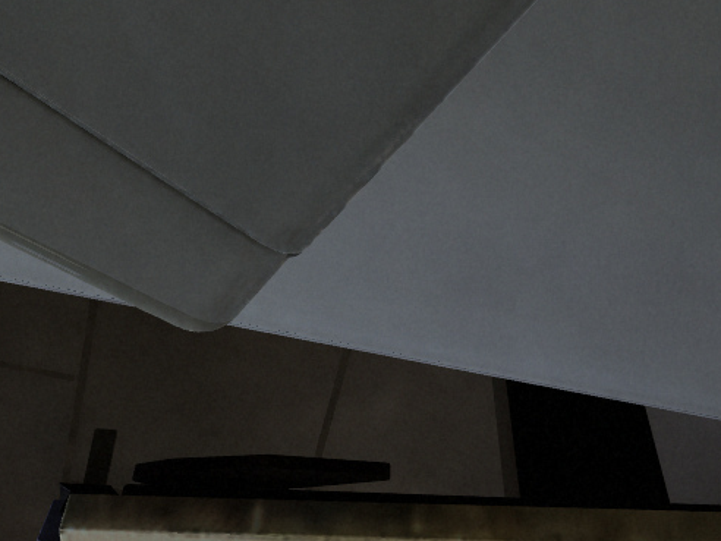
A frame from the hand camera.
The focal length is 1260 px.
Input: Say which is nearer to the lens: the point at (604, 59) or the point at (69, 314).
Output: the point at (604, 59)
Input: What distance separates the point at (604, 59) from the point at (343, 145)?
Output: around 345 mm
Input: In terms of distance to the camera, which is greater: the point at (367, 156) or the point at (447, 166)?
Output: the point at (447, 166)
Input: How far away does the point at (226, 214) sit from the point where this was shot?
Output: around 219 mm
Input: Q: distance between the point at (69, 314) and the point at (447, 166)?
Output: around 1056 mm
